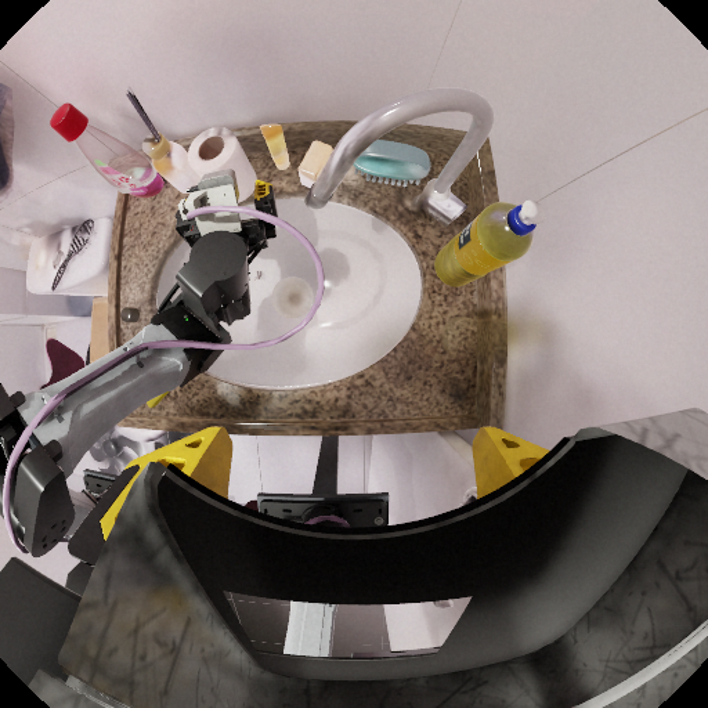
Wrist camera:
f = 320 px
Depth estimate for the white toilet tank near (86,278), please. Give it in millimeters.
578mm.
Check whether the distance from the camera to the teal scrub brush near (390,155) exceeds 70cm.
No.
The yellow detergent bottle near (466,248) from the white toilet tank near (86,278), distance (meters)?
0.819m.
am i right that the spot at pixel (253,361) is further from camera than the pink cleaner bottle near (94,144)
Yes.
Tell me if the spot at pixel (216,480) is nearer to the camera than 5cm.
No.
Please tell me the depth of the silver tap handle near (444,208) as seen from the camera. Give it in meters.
0.375m.
